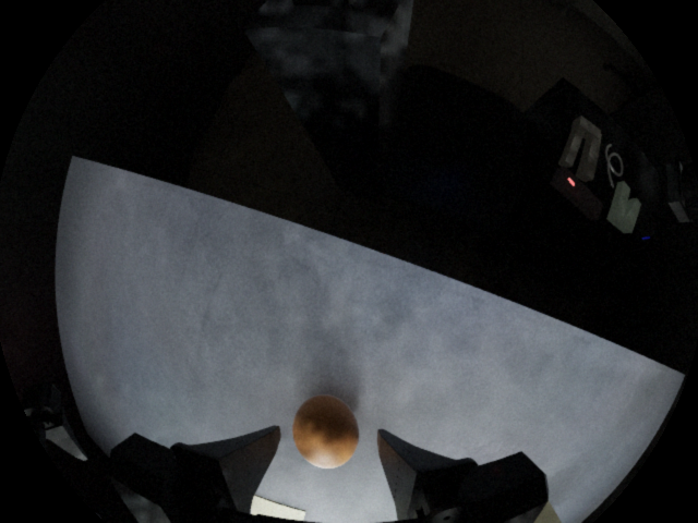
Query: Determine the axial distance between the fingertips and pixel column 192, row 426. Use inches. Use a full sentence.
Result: The remaining forward travel before the fingers are even with pixel column 192, row 426 is 1.6 in.
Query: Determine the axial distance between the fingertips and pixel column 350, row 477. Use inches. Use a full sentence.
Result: The remaining forward travel before the fingers are even with pixel column 350, row 477 is 1.2 in.
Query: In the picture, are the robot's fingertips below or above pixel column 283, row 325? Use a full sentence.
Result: The robot's fingertips appear below pixel column 283, row 325 in the picture.
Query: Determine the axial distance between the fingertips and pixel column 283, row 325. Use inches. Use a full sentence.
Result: The remaining forward travel before the fingers are even with pixel column 283, row 325 is 0.7 in.
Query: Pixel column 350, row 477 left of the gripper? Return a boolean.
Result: false
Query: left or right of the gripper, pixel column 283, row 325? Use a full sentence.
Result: With respect to the fingers, pixel column 283, row 325 is located on the left.
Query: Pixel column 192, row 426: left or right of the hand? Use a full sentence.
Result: Relative to the gripper, pixel column 192, row 426 is on the left.
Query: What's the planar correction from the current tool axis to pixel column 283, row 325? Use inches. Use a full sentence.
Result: The in-plane displacement from the gripper axis to pixel column 283, row 325 amounts to 1.2 in to the left and 2.9 in up.
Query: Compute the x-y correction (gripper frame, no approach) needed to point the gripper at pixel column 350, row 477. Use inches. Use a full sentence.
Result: To line the gripper up with pixel column 350, row 477 in its own frame, it should move 0.6 in to the right and 3.1 in down.
